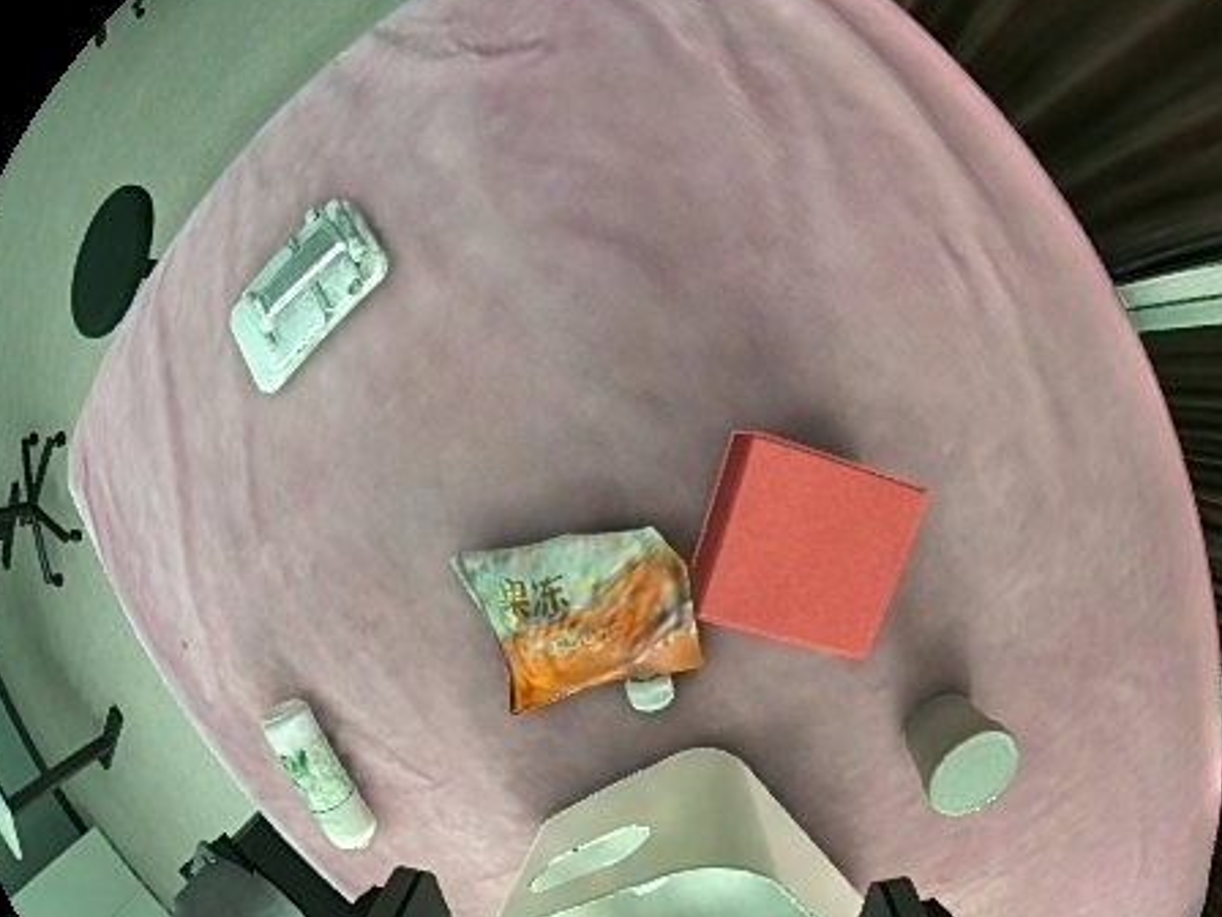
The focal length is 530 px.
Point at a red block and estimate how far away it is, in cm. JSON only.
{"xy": [833, 590], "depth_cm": 18.5}
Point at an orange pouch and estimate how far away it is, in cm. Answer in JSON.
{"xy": [623, 593], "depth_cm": 23.2}
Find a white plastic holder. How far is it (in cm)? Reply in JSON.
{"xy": [325, 274], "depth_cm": 21.7}
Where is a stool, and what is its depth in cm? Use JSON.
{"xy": [143, 263], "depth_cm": 48.0}
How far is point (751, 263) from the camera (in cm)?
23.0
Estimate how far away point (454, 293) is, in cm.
23.3
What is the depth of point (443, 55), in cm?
20.2
